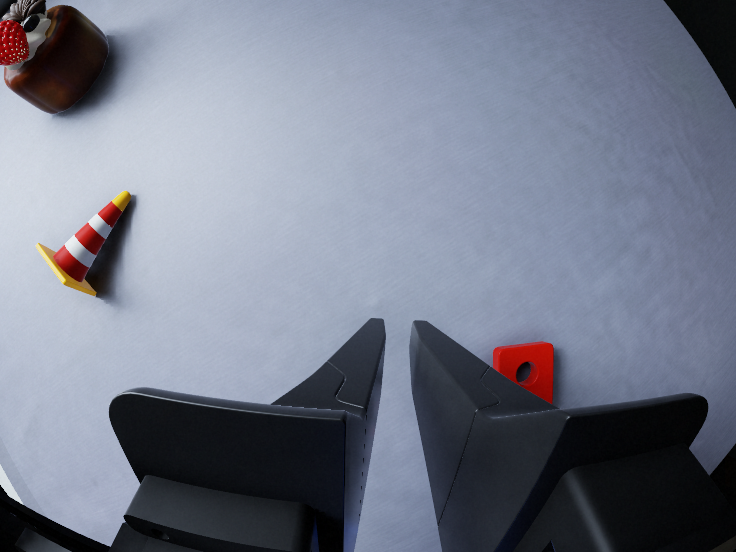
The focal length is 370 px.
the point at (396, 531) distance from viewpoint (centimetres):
14
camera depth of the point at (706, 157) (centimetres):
15
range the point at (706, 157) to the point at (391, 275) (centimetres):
21
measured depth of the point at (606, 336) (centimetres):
14
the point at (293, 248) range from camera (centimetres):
14
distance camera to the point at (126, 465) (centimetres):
14
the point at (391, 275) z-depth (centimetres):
14
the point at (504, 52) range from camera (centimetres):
15
